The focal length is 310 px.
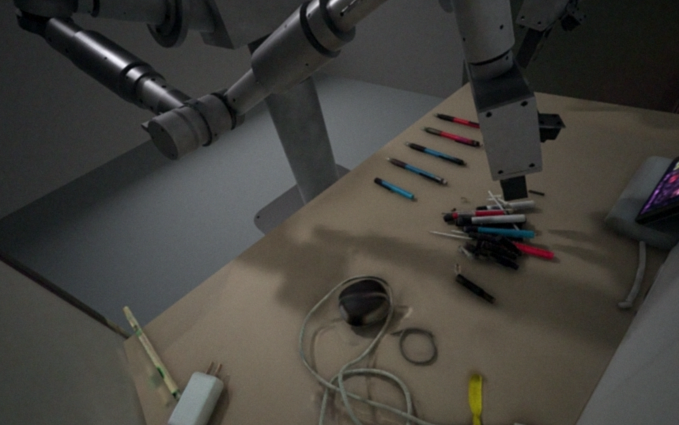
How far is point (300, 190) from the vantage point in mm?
1109

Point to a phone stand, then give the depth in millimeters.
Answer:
(669, 237), 384 millimeters

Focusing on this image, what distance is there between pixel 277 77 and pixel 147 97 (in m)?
0.214

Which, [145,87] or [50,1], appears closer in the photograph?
[145,87]

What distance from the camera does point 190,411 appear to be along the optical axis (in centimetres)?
34.8

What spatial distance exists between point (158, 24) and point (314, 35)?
506 millimetres

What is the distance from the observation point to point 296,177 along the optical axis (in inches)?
41.97

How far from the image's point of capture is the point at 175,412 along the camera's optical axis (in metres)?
0.350

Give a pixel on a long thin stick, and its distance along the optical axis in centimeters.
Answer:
(132,321), 47.1 centimeters

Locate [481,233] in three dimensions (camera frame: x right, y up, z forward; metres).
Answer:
(0.199, -0.028, 0.449)

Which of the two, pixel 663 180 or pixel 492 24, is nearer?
pixel 492 24

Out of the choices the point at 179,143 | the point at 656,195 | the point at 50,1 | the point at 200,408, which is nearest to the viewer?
the point at 200,408

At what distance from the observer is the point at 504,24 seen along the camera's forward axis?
0.272 meters

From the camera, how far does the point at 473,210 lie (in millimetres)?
482

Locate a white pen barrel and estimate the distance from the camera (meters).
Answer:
(499, 219), 0.450 meters

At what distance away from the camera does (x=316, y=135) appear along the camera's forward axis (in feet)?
3.083

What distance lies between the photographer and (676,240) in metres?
0.382

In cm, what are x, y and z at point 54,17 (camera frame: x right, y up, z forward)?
(-47.1, 32.1, 47.4)

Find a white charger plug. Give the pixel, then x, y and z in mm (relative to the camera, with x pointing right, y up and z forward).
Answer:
[192,405], at (-168, -219, 352)

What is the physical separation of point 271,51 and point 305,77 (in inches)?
1.80

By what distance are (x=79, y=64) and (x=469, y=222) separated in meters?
0.633
